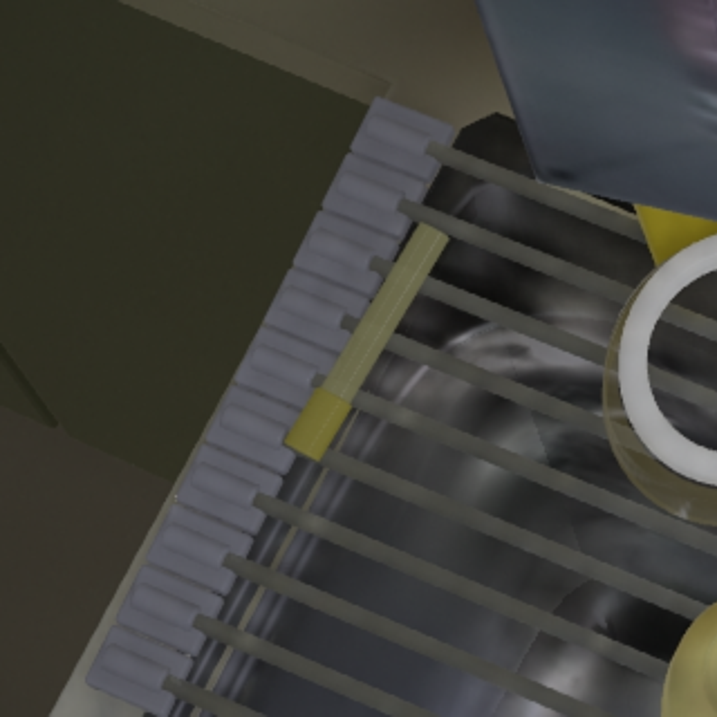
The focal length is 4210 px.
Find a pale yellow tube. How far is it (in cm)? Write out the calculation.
Position in the image: (408, 274)
Endpoints: (301, 452), (435, 228)
Apparent size = √((435 − 301)² + (452 − 228)²) = 261 px
True size ≈ 7.8 cm
Depth = focal length × true size ÷ apparent size = 4210 × 7.8 ÷ 261 = 125.8 cm
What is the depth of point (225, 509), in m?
1.229
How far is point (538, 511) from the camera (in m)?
1.367
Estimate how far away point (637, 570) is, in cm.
140.9
